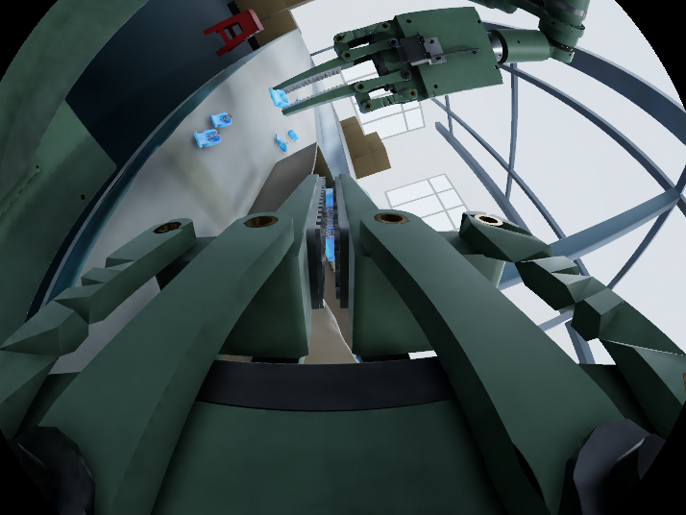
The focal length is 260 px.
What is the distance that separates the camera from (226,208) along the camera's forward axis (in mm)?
237

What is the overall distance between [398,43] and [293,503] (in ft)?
0.918

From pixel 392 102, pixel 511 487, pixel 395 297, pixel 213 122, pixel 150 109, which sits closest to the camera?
pixel 511 487

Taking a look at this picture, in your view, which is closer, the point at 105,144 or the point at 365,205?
the point at 365,205

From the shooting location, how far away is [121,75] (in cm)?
70.5

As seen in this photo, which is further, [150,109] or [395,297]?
[150,109]

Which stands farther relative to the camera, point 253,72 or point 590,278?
point 253,72

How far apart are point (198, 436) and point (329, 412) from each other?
0.011 meters

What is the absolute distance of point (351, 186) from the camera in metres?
0.088

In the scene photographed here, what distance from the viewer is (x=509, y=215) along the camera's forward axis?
150.3 centimetres

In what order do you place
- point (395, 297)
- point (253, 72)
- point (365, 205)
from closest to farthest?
point (395, 297), point (365, 205), point (253, 72)

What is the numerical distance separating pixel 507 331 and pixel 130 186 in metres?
0.193

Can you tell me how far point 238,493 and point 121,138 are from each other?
1.296 meters

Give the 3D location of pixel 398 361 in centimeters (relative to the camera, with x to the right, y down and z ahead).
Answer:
(0.5, 1.0, 2.3)

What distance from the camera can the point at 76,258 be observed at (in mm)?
82

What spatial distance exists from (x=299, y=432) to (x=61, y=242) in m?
0.604

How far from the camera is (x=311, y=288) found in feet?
0.201

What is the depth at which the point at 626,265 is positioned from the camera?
568 mm

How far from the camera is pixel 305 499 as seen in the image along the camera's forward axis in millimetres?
11

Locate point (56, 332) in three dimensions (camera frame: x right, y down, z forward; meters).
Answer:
(-0.033, 0.009, 0.016)

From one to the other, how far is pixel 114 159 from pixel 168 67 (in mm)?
894

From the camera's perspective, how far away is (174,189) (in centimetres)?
16.9

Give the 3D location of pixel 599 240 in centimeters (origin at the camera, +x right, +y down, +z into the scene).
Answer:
(51.9, -3.2, 34.6)
